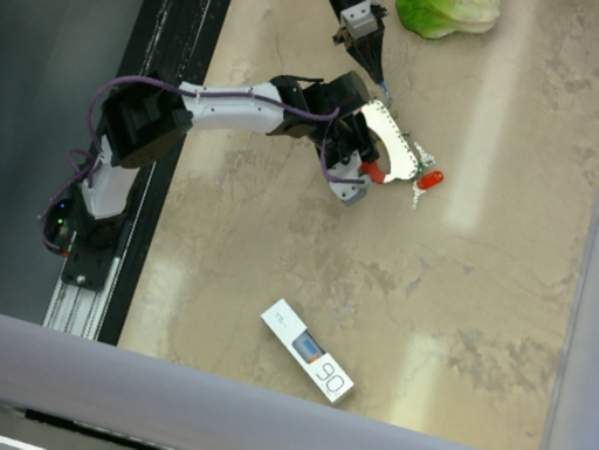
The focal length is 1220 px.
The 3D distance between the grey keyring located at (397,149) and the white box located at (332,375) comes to 0.40 meters.
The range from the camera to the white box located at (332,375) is 1.92 meters.
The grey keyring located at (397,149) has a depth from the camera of 2.05 meters.
